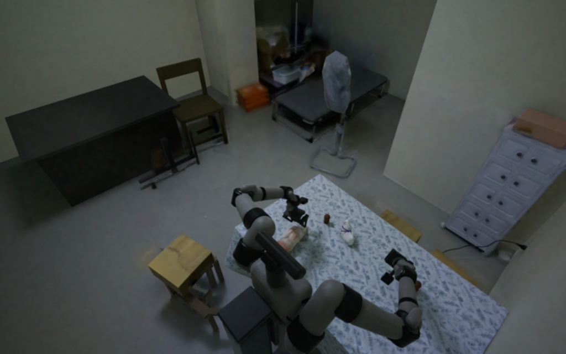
I want to know how far the black table at (69, 142) is from the white cabinet at (497, 192). I need it in m. A rough figure will do.
3.2
For the stool at (179, 277) and the wooden chair at (202, 113), whose distance to the camera is larger?
wooden chair
which of the covered fan at (339, 95) and the camp bed at (313, 121) does the camera see from farther away
camp bed
Compute the depth of point (290, 239) in camera coordinates. I need it in m. A rough figure will do.
1.5
